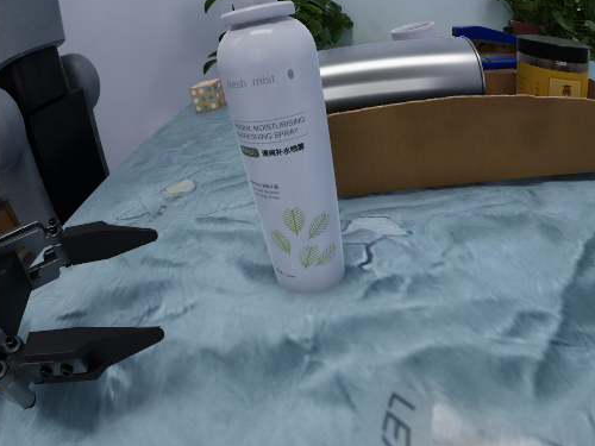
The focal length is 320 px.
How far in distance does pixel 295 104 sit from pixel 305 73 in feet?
0.044

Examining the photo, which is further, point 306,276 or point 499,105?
point 499,105

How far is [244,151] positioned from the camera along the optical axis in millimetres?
142

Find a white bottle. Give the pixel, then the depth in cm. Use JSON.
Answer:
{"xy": [287, 87], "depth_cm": 11.8}

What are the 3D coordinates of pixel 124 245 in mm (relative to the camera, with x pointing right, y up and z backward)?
(-102, -14, -171)

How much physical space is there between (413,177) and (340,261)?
0.366ft

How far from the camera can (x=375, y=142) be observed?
23.5cm

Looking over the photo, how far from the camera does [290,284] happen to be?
187 millimetres

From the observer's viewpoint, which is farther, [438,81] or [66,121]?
[66,121]

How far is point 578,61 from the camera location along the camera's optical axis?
19.2 centimetres

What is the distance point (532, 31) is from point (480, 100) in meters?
0.879

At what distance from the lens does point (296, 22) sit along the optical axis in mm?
114

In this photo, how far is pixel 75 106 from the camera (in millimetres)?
461

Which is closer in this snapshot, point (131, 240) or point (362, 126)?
point (131, 240)

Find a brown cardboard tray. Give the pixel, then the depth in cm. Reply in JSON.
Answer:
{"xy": [406, 130], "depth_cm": 22.6}

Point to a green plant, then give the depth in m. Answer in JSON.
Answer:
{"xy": [530, 2], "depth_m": 0.557}

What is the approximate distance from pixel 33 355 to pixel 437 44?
1.023 feet

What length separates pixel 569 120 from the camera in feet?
0.627

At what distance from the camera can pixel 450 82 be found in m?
0.208

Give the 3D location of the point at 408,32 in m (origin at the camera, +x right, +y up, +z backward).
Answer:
(0.125, 0.212, -0.299)
